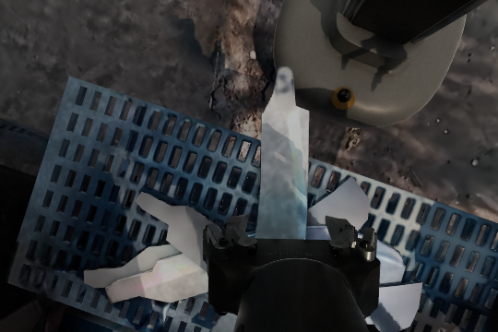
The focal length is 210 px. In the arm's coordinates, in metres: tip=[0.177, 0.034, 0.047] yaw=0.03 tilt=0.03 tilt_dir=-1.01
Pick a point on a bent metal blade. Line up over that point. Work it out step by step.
Bent metal blade: at (289, 211)
Spot straight below the gripper: (285, 210)
Error right in the image ≈ 0.005 m
Error up in the image ≈ -0.002 m
Image right, in the arm's axes = (cos(yaw), sin(yaw)) = (cos(0.03), sin(0.03)) = (1.000, 0.030)
Image up, in the arm's axes = (-sin(yaw), cos(yaw)) = (-0.030, 1.000)
Move = error right * image right + error up * image up = 0.005 * (1.000, 0.030) + (-0.002) * (-0.030, 1.000) = (0.005, -0.002) m
Goal = tip + move = (0.177, 0.034) + (0.005, -0.002) = (0.182, 0.032) m
Distance to move = sqrt(0.005^2 + (-0.002)^2) = 0.005 m
Already lined up (within 0.02 m)? 0.005 < 0.02, so yes
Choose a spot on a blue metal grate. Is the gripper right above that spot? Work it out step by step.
Blue metal grate: at (52, 173)
Spot straight below the gripper: (285, 210)
Error right in the image ≈ -0.299 m
Error up in the image ≈ 0.037 m
Image right, in the arm's axes = (cos(yaw), sin(yaw)) = (cos(0.03), sin(0.03)) = (1.000, 0.030)
Image up, in the arm's axes = (-sin(yaw), cos(yaw)) = (-0.030, 1.000)
Move = error right * image right + error up * image up = -0.299 * (1.000, 0.030) + 0.037 * (-0.030, 1.000) = (-0.300, 0.028) m
Goal = tip + move = (0.177, 0.034) + (-0.300, 0.028) = (-0.123, 0.062) m
Distance to move = sqrt((-0.300)^2 + 0.028^2) = 0.301 m
Lined up (within 0.02 m)? 0.301 >= 0.02, so no
